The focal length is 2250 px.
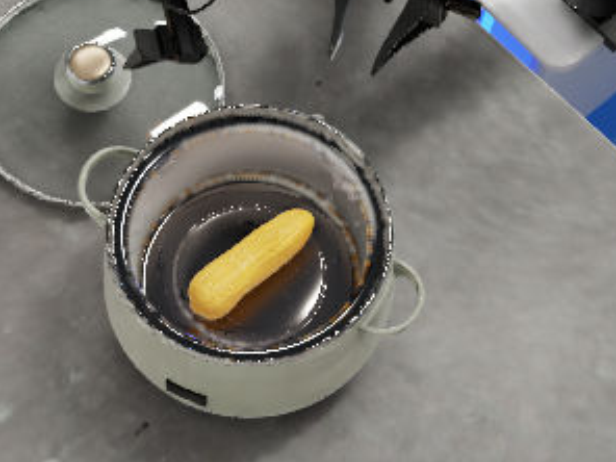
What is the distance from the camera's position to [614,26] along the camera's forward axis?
2084 millimetres

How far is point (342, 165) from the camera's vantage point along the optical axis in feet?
6.191

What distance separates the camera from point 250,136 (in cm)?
190.9

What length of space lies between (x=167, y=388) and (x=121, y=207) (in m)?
0.156

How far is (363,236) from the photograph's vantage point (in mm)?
1901

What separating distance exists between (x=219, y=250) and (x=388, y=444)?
0.219m

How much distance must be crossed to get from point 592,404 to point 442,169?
25.6 cm

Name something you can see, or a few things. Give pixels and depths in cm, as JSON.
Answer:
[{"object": "green pot", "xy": [304, 325], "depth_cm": 190.9}, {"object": "yellow corn", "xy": [236, 279], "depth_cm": 188.3}]

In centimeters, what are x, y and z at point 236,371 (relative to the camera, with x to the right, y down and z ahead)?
(-5.8, 11.3, 180.8)

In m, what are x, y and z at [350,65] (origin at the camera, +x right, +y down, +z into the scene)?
(0.039, -0.152, 2.072)

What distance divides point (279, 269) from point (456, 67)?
28.5 cm

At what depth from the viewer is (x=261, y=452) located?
190.7cm

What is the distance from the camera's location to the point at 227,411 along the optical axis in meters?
1.876

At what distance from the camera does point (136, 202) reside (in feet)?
6.139

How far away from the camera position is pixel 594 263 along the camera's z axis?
199.2 cm
